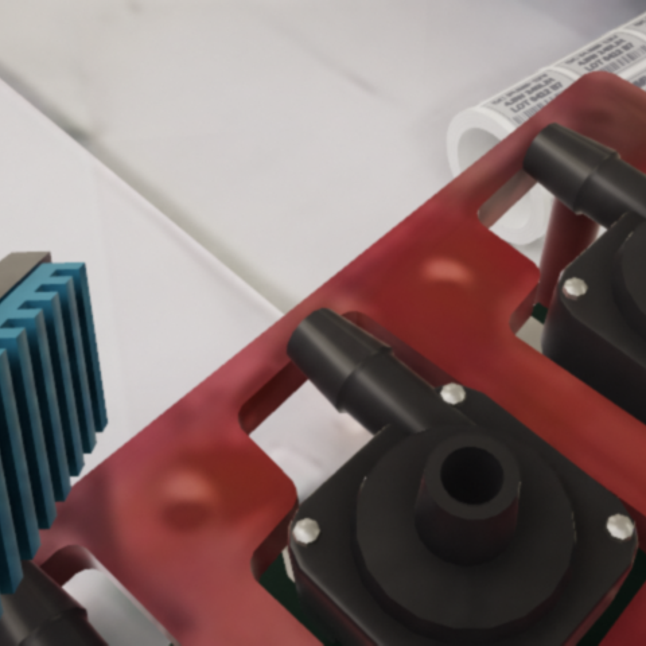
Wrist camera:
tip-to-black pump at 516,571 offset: 18 millimeters right, 43 millimeters down, 24 millimeters forward
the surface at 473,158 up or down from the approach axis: Down
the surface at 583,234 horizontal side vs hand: Right
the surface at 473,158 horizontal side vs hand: Right
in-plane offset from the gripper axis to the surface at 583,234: 47 millimeters right, 27 millimeters down
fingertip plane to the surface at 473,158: 252 millimeters
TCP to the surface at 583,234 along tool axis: 127 millimeters
